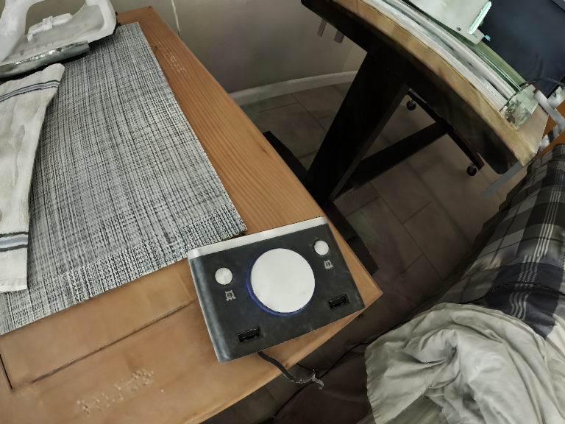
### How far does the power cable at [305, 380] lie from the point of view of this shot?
22.1 centimetres.

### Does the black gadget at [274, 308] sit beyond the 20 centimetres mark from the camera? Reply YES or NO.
NO.

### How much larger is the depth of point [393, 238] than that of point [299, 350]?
85.9 centimetres.

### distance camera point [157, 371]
17.6 centimetres.

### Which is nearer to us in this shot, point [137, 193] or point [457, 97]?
Point [137, 193].

